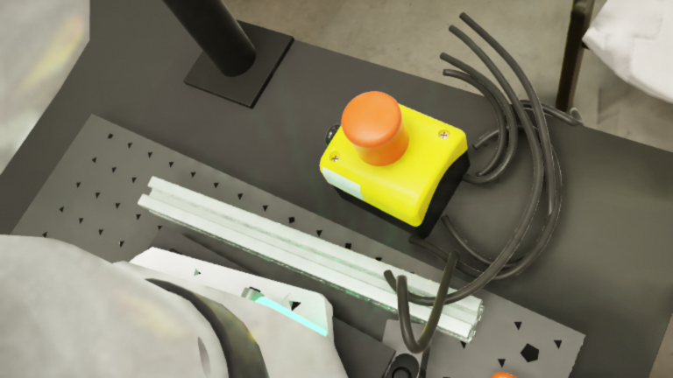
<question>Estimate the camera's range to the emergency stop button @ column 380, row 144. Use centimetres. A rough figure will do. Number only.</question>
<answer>37</answer>
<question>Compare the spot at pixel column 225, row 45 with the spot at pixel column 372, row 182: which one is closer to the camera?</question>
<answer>spot at pixel column 372, row 182</answer>
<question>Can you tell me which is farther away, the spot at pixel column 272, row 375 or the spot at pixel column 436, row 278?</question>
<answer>spot at pixel column 436, row 278</answer>
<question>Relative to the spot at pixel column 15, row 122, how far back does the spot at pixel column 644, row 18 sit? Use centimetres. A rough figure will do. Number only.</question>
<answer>93</answer>
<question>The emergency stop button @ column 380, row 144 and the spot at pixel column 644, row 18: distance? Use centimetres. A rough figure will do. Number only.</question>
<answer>87</answer>
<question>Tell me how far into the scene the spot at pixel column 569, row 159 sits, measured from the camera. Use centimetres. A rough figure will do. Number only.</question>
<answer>42</answer>
